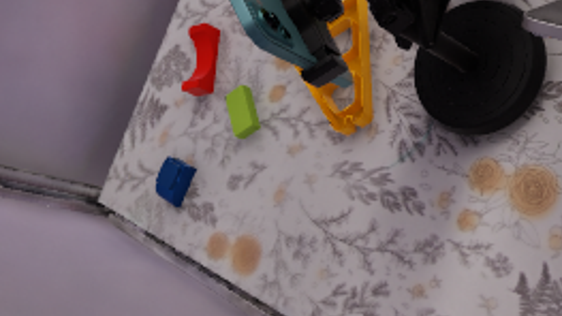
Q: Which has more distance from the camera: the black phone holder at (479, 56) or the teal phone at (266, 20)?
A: the black phone holder
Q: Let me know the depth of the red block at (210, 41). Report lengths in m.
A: 0.80 m
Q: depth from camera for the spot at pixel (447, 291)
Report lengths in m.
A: 0.56 m
